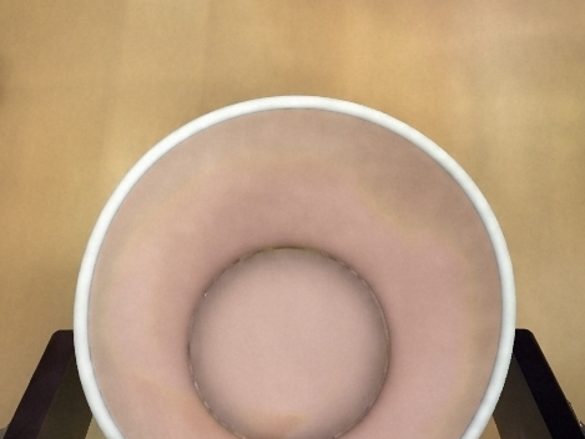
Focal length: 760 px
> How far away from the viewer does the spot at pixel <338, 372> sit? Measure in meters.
0.214
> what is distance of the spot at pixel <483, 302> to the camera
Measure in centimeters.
14.6
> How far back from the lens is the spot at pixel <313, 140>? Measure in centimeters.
15.7
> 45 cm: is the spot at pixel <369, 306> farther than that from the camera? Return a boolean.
false
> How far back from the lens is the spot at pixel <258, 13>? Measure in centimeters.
24.9
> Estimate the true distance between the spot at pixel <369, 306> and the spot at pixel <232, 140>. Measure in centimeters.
8.5
